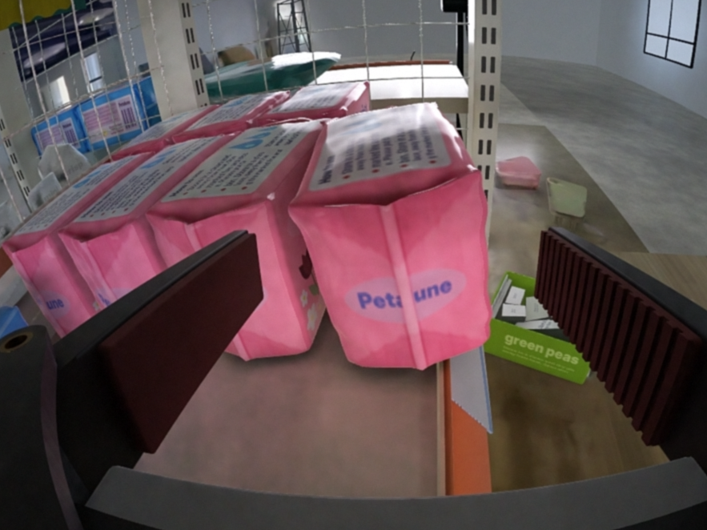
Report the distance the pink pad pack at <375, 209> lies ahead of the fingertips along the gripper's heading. ~1.6 cm
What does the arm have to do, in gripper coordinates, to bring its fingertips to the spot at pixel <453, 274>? 2.3 cm right, then 1.9 cm down, then 3.2 cm forward
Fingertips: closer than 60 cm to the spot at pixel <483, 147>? Yes
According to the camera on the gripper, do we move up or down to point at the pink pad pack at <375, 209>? Up
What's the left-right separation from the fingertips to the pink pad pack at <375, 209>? 0.8 cm left
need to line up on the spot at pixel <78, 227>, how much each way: 18.6 cm left, then 0.8 cm up
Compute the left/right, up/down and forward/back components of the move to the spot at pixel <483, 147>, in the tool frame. 10.1 cm right, then 3.2 cm up, then 33.9 cm forward
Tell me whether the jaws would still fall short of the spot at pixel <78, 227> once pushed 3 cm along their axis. Yes
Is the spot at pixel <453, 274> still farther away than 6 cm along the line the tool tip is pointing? No
